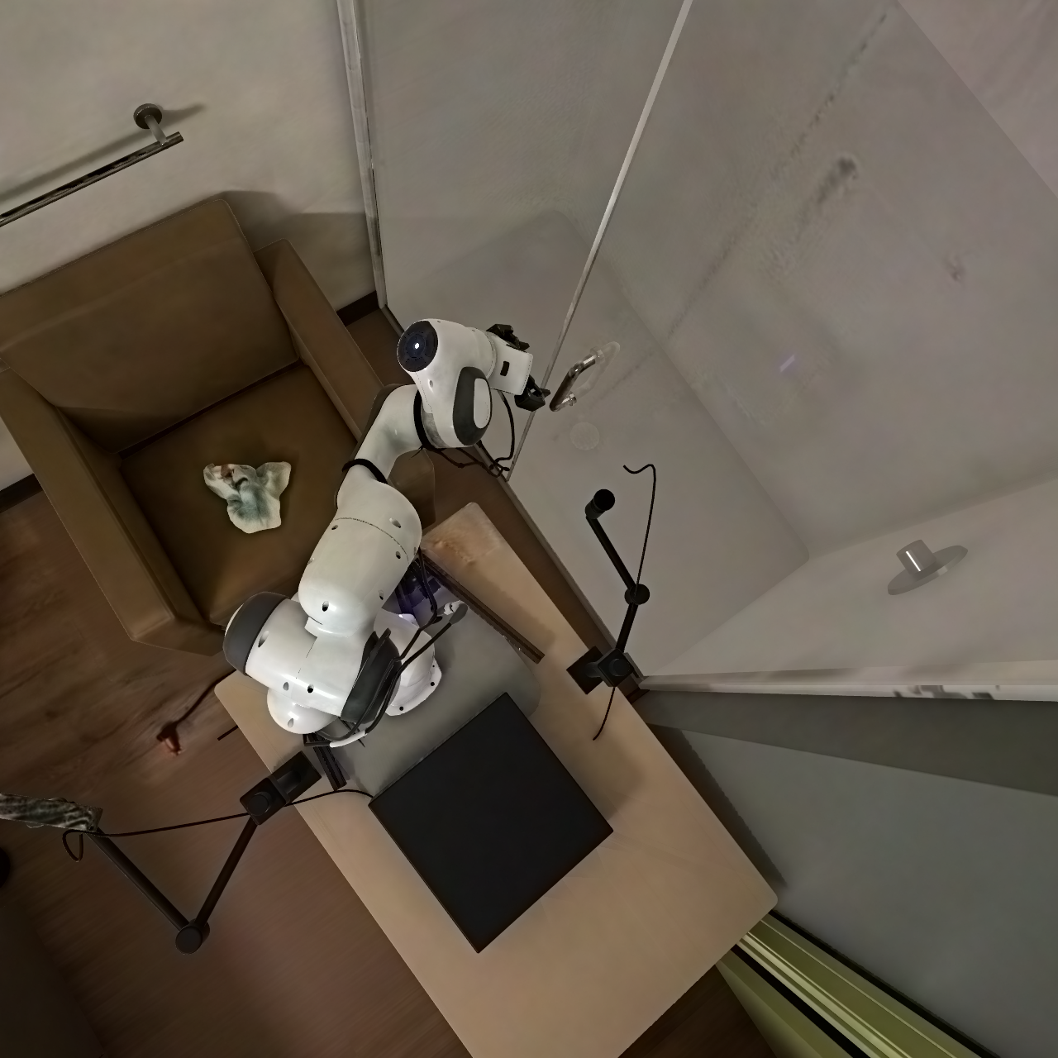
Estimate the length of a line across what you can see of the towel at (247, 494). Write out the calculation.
Actual span ≈ 17.3 cm
Endpoints: (247, 465), (249, 533)
Span in pixels = √((249 − 247)² + (533 − 465)²) = 68 px
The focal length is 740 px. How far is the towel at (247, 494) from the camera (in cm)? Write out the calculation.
Depth = focal length × actual span / span in pixels = 740 × 17.3 / 68 = 188.3 cm
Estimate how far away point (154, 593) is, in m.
1.621
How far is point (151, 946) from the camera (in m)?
2.086
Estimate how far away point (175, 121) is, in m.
1.444
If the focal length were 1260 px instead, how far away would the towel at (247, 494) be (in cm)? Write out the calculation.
Depth = focal length × actual span / span in pixels = 1260 × 17.3 / 68 = 320.6 cm
